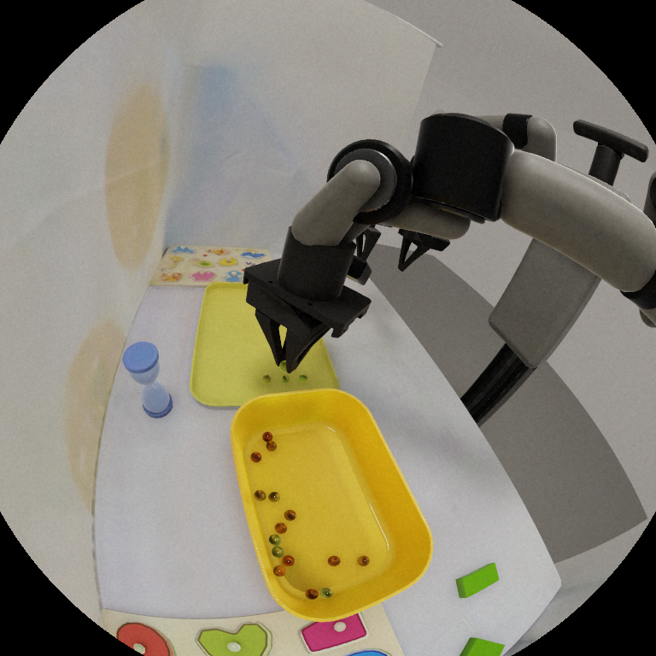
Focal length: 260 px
From where the camera sits, does the wooden animal puzzle board located at <213, 259> lie nearer than the wooden shape puzzle board located at <374, 615>? Return a boolean. false
Taking depth into account, what's the distance between the surface at <412, 527> and the surface at <519, 384>? 61.3 centimeters
The green block located at <471, 582> from the wooden animal puzzle board located at <213, 259>, distance? 76.9 centimeters
How far is the green block located at <471, 582> from me, looking through this camera? 15.8 centimeters
The surface at <272, 381> farther than the blue sand timer located at <141, 356> by? 14.0 centimeters
Depth reading at the surface at <186, 269>? 51.7 centimeters
